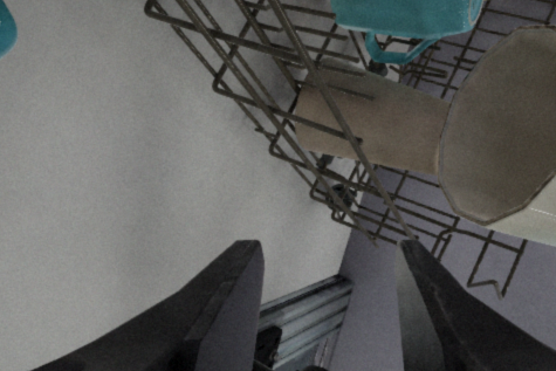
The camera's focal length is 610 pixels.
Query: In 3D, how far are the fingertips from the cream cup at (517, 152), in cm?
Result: 18.6 centimetres.
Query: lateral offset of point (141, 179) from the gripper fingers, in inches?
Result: Left: 5.7 inches.
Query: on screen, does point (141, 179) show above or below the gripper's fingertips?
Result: Above.
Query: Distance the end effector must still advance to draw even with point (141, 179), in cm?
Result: 22.1 centimetres.
